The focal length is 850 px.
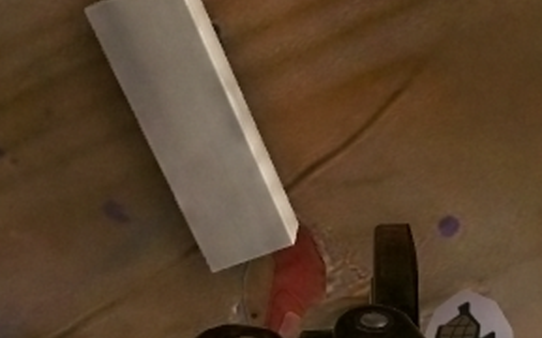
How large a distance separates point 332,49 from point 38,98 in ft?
0.262

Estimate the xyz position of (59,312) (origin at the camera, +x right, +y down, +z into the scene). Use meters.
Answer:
(-0.062, 0.042, 0.258)

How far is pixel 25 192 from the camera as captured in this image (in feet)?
0.811

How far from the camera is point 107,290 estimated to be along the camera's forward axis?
25.4 centimetres

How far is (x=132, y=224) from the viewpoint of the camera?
0.810ft

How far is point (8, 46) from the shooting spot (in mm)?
234

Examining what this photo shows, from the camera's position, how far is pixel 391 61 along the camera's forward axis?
22.4 cm

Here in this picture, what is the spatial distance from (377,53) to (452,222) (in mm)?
52

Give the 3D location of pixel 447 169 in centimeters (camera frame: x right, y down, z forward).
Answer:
(4.9, 0.0, 23.1)

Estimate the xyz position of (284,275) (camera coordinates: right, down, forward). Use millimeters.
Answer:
(4, 31, 247)

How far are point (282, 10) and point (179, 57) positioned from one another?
0.098 feet

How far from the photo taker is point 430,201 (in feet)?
0.771

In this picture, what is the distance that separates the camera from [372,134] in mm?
231

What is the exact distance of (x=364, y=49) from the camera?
224 mm

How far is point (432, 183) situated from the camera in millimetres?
233
